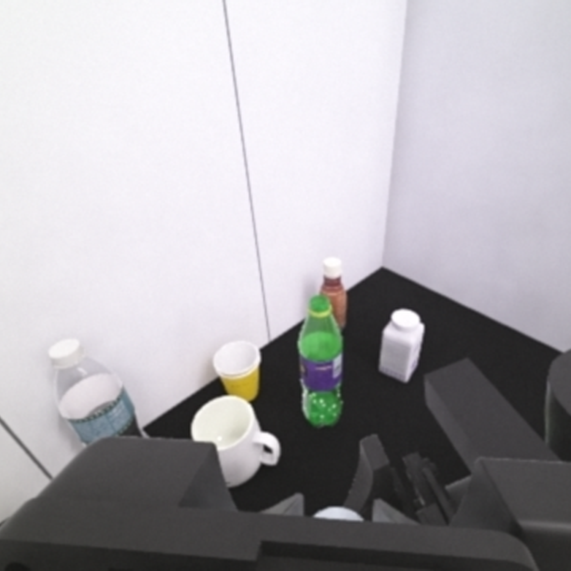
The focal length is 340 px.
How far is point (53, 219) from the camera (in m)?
0.37
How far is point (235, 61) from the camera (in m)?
0.45
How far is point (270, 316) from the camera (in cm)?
69.5
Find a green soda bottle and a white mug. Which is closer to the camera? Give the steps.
Green soda bottle: at (319, 368), depth ≈ 46.4 cm
White mug: at (243, 429), depth ≈ 53.5 cm
Depths: 46.4 < 53.5
Closer: green soda bottle
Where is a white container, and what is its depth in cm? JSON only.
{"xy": [395, 344], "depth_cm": 58.8}
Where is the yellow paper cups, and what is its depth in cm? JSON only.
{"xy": [240, 354], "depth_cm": 60.3}
